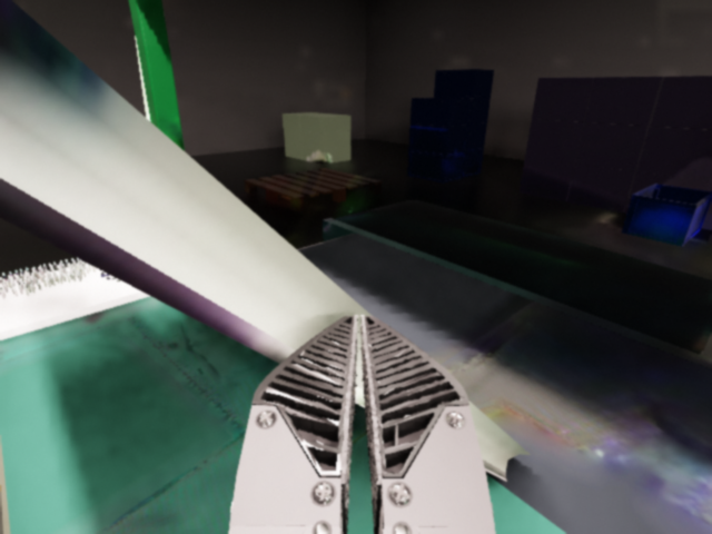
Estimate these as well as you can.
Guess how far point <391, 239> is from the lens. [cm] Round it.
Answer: About 103 centimeters.
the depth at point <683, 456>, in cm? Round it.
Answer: I'd say 42 centimeters.
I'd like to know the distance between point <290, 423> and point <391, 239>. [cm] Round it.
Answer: Roughly 94 centimeters.
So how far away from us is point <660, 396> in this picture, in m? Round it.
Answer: About 0.50 meters from the camera.
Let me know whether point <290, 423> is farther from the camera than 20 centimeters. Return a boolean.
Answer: false
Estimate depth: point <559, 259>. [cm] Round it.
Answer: Point <559, 259> sits about 92 centimeters away.
